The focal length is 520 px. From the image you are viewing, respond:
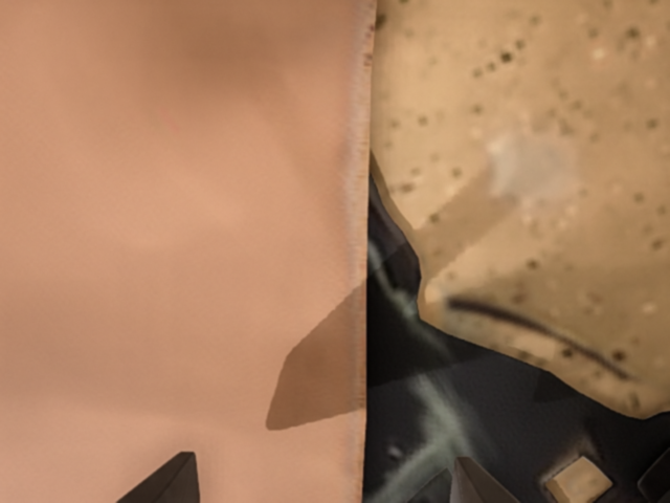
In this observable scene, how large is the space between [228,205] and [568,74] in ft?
0.262

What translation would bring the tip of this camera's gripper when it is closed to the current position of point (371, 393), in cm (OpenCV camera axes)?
(1.0, -1.3, 1.5)

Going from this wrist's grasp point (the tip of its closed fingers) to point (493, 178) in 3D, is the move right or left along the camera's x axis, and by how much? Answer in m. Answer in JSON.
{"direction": "right", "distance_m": 0.038}

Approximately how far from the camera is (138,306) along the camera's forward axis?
4.46 inches

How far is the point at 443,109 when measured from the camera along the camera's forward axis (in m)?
0.116

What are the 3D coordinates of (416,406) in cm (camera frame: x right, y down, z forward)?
(1.9, 3.5, 12.0)

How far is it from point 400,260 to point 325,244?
0.058 feet

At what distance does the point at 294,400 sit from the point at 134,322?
0.128 ft

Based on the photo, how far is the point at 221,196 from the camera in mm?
111

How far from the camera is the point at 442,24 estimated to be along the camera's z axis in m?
0.114

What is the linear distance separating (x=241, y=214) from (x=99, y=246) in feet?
0.103

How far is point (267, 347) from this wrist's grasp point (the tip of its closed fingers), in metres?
0.029

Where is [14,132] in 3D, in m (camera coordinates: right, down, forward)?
(-0.067, -0.025, 0.109)

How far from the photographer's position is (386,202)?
0.117m

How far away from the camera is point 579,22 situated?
114 millimetres

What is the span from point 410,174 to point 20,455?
0.107 metres

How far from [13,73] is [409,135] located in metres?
0.084

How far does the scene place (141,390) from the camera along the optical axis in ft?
0.377

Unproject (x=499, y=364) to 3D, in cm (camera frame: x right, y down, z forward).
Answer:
(3.8, 2.6, 11.9)

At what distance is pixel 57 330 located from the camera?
0.114m

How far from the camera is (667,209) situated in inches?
4.63
